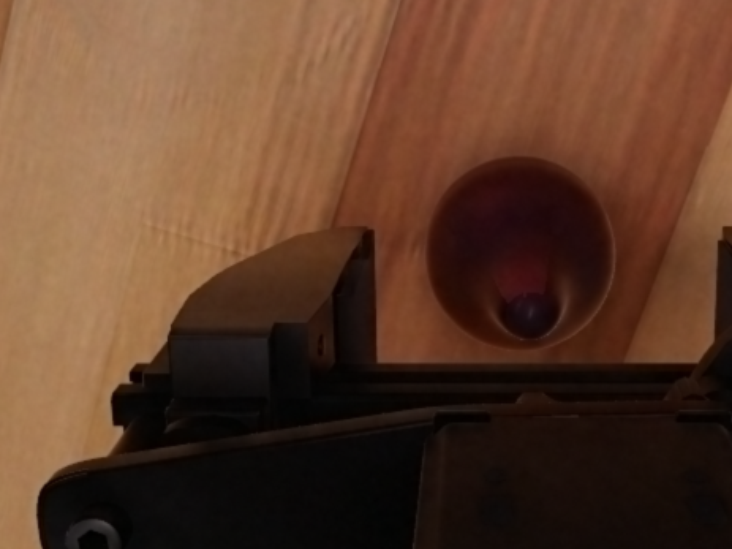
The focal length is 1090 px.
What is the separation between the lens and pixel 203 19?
0.188 meters

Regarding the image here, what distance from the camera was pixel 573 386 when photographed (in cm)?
12.0

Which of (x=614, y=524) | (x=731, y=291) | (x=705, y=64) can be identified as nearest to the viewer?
(x=614, y=524)

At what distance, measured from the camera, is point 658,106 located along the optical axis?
7.32 inches

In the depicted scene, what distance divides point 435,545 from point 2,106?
0.142 metres

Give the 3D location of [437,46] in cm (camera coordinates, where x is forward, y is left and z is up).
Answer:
(18.6, -1.2, 3.9)

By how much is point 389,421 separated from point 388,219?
9.7 centimetres

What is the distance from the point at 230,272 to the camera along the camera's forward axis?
0.447 feet

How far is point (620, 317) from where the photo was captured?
19.8 cm

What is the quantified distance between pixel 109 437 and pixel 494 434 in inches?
5.20

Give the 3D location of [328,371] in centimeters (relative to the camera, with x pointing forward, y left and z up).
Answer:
(12.7, 0.4, -1.1)

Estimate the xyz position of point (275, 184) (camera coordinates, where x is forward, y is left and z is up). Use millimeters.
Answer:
(196, 16, 16)

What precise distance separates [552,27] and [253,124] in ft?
0.179

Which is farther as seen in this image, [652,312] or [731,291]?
[652,312]

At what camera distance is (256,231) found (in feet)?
0.654

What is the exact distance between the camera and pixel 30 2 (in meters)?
0.190

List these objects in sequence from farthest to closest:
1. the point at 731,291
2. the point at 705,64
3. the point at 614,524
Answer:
the point at 705,64 > the point at 731,291 > the point at 614,524

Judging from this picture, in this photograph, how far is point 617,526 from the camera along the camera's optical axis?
0.267 ft

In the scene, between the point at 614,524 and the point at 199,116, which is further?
the point at 199,116

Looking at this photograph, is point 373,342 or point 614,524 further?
point 373,342

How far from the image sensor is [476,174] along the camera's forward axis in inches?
7.03

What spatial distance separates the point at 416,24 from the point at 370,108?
1.7cm

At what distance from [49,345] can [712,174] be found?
4.90 inches
